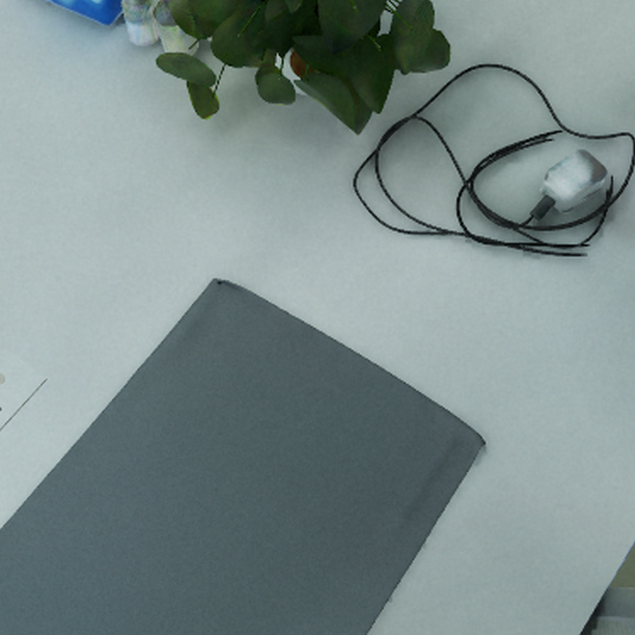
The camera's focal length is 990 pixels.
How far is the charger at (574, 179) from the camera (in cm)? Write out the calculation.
Real size ≈ 6.3 cm
Edges: (554, 200), (595, 158)
Size in pixels = sqrt((595 - 554)^2 + (200 - 158)^2) = 59 px
Distance = focal length * real size / size in pixels = 990 * 6.3 / 59 = 105.7 cm
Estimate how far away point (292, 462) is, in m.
0.988
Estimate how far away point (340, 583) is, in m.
0.928
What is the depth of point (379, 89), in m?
1.050
